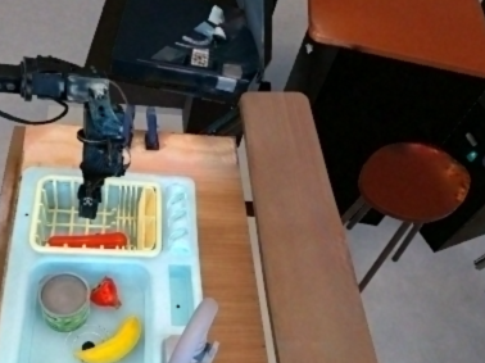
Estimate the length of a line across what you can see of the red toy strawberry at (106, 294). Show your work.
Actual size ≈ 4.6 cm
Edge pixels: (96, 284), (119, 307)
Size in the image = √((119 - 96)² + (307 - 284)²) = 33 px
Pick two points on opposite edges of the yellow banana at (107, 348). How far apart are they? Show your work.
Actual size ≈ 8.2 cm
Edge pixels: (87, 361), (141, 327)
Size in the image = √((141 - 87)² + (361 - 327)²) = 64 px
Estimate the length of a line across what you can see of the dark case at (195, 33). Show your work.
Actual size ≈ 32.9 cm
Edge pixels: (118, 33), (263, 33)
Size in the image = 263 - 118 = 145 px
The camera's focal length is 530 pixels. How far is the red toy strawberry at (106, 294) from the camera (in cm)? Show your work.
Depth = focal length · actual size / size in the image = 530 · 4.6 / 33 = 73.9 cm
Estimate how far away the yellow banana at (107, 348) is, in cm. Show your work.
Depth = focal length · actual size / size in the image = 530 · 8.2 / 64 = 67.9 cm
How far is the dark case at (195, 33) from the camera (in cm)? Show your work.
Depth = focal length · actual size / size in the image = 530 · 32.9 / 145 = 120.3 cm
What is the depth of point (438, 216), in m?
1.415
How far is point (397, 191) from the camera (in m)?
1.437
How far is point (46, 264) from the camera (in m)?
0.723
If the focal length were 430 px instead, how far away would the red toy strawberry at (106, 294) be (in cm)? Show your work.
Depth = focal length · actual size / size in the image = 430 · 4.6 / 33 = 59.9 cm
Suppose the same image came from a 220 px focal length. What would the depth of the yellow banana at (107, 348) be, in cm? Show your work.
Depth = focal length · actual size / size in the image = 220 · 8.2 / 64 = 28.2 cm
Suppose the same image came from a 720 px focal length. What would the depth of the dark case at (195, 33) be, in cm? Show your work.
Depth = focal length · actual size / size in the image = 720 · 32.9 / 145 = 163.4 cm
